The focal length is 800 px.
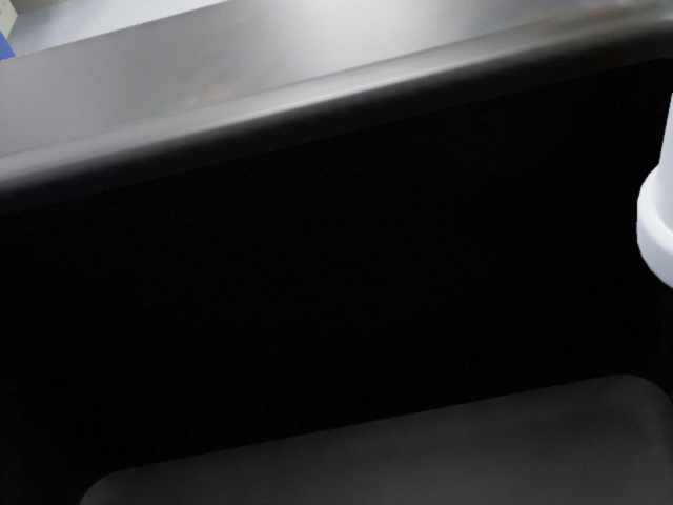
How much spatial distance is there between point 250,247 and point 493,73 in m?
0.196

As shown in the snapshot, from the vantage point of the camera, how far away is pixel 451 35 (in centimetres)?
46.1

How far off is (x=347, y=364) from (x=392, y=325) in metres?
0.053

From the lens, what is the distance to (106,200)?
50.3 centimetres

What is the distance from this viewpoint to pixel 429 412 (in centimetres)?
64.8

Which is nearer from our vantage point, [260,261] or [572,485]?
[260,261]

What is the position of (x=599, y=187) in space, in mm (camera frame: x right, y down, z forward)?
(170, -42, 517)

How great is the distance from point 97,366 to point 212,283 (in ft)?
0.409

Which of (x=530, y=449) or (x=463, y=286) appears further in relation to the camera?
(x=530, y=449)

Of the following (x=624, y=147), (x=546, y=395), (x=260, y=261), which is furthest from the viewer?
(x=546, y=395)

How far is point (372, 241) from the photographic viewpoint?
53.6 centimetres

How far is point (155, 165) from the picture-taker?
0.472 metres

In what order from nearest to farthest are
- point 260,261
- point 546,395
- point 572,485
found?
point 260,261 → point 572,485 → point 546,395

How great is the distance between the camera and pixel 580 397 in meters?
0.631

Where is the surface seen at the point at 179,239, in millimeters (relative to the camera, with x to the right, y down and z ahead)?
(-104, -9, 526)

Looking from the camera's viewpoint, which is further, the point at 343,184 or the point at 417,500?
the point at 417,500

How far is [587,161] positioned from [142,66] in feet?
0.960

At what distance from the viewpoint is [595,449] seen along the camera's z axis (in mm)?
605

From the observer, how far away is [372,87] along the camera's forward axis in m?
0.451

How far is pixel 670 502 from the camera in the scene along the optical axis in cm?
56.4

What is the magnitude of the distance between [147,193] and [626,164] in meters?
0.302

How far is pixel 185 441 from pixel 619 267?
371 millimetres

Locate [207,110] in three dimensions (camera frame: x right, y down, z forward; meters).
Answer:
(-0.075, -0.083, 0.468)
